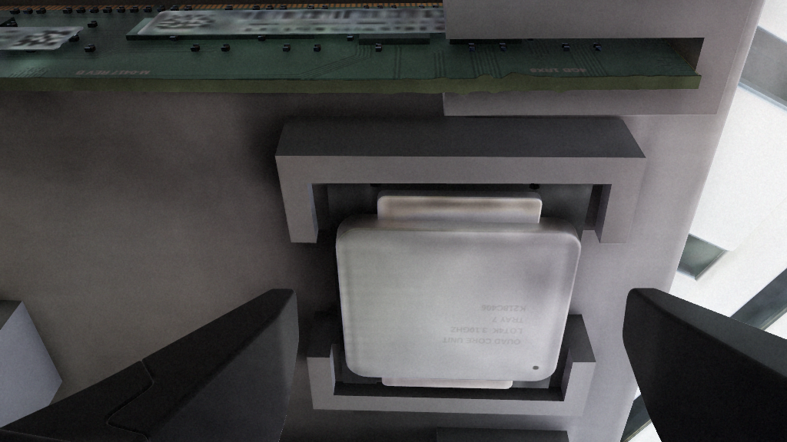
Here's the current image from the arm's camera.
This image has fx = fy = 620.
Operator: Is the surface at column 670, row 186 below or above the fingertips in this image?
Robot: above
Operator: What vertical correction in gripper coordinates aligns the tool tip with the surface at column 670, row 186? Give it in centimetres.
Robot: up: 2.0 centimetres
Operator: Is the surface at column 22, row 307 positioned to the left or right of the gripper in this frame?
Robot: left
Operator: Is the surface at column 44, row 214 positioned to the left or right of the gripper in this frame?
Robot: left
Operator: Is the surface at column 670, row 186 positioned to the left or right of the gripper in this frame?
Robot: right
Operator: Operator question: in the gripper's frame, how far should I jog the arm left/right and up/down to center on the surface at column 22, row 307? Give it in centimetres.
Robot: left: 9.6 centimetres, then down: 1.3 centimetres
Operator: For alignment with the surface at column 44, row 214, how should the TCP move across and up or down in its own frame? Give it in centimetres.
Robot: left: 8.3 centimetres, then up: 1.1 centimetres
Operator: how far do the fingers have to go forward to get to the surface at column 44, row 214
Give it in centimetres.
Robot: 2.1 centimetres
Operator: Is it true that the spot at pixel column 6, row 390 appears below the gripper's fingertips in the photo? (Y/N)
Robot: Y
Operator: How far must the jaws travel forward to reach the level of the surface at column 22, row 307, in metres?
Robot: 0.028 metres
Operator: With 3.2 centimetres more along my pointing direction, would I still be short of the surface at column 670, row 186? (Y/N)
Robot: N
